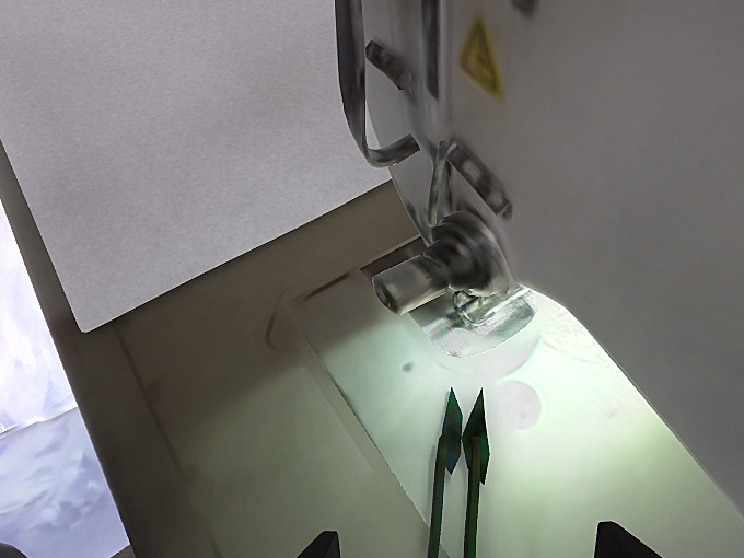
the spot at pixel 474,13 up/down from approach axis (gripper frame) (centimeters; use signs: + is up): +9.8
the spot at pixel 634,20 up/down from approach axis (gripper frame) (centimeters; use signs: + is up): +9.3
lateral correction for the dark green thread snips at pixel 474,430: right
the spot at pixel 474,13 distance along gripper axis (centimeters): 4.7
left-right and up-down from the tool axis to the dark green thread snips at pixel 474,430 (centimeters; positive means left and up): -1.3, -5.9
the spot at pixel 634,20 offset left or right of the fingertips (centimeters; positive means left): -2.2
